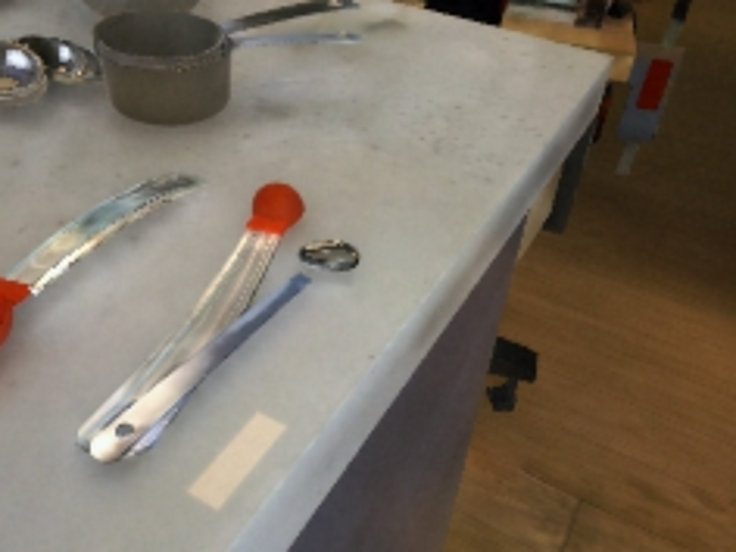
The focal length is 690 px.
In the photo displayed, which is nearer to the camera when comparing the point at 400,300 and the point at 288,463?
the point at 288,463

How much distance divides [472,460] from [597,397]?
0.319 meters

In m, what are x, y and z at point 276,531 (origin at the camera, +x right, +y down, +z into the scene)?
(-0.024, 0.068, 0.180)

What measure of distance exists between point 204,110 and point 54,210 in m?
0.082

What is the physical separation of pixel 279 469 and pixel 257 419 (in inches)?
0.68

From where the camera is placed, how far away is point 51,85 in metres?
0.330

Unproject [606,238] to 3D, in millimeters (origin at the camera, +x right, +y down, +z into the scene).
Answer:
(633, -97, 1829)

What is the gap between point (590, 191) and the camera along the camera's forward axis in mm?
2002

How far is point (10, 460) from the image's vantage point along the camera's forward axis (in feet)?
0.566

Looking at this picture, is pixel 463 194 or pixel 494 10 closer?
pixel 463 194

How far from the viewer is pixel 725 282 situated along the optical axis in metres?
1.713

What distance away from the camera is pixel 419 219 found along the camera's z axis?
0.262m

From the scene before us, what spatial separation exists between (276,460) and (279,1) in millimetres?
338

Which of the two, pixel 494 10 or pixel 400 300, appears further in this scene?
pixel 494 10

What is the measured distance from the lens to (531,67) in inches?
14.84

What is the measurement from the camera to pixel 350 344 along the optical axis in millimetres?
210

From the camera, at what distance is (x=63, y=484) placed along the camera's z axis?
0.551 ft
